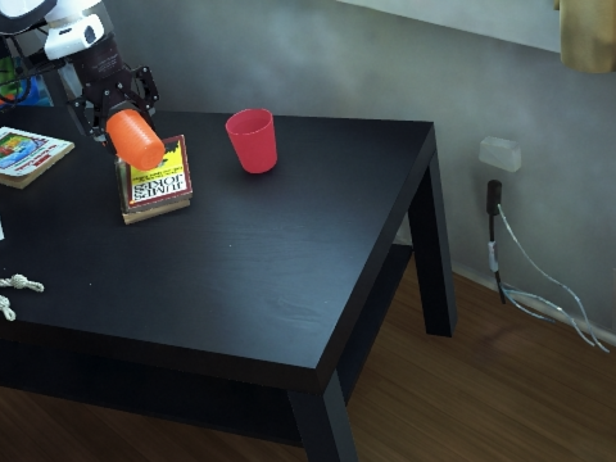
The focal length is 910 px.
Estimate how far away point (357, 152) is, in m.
1.46
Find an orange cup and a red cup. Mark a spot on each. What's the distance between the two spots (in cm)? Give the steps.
Orange cup: at (125, 130), depth ≈ 141.2 cm
Red cup: at (259, 127), depth ≈ 147.9 cm
Difference in the image plane ≈ 20.8 cm
Depth difference = 147.9 − 141.2 = 6.7 cm
Total distance = √(difference in the image plane² + depth difference²) = √(20.8² + 6.7²) = 21.9 cm
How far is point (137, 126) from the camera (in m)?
1.42
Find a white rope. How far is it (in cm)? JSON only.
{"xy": [4, 304], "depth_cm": 131.2}
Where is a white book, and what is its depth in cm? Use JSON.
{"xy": [26, 150], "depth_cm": 166.0}
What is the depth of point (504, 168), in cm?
156.5
